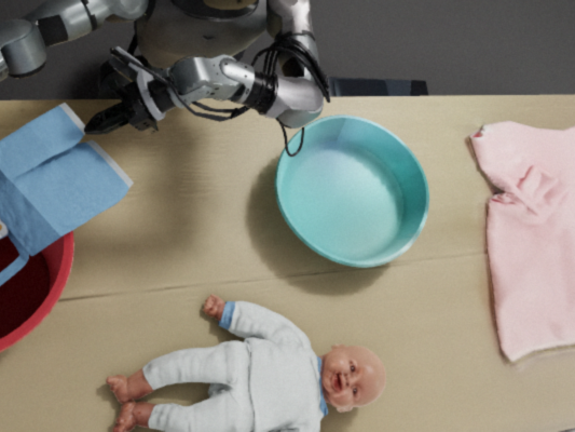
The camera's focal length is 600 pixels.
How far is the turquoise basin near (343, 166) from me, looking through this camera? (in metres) 1.35 meters
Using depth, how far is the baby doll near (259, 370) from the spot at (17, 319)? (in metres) 0.44 meters
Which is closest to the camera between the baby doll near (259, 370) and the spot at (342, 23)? the baby doll near (259, 370)
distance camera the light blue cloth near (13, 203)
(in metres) 0.84 meters
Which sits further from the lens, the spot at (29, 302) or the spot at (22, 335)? the spot at (29, 302)
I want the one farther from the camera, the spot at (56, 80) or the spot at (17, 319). the spot at (56, 80)
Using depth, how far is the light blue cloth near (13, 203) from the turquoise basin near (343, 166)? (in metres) 0.73 meters
